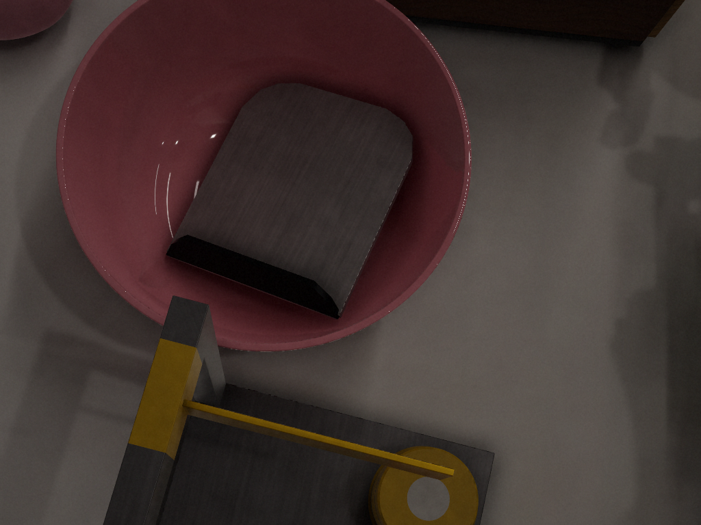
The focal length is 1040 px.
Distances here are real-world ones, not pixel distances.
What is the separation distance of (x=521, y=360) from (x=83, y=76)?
211 millimetres

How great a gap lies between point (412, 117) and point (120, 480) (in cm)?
21.2

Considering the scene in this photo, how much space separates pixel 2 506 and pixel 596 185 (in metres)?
0.28

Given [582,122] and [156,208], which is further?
[582,122]

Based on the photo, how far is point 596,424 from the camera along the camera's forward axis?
0.43 metres

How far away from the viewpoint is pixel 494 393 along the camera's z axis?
434 mm

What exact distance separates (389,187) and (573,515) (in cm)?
15.4

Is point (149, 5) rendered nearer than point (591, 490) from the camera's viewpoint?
Yes

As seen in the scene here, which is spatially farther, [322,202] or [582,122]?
[582,122]

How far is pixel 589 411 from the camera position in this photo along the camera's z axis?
436 millimetres

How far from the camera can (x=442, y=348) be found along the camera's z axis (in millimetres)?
437

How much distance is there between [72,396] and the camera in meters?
0.42

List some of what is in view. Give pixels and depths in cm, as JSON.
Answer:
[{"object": "plate", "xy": [281, 184], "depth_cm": 41.8}]

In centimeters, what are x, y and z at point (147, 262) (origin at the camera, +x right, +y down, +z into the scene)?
(-8.0, 0.0, 41.1)

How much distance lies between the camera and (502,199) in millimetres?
456

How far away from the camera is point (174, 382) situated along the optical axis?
26.9 cm

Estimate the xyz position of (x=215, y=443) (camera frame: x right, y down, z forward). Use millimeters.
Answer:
(-53, 72, 411)

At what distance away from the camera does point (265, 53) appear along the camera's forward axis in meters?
0.43
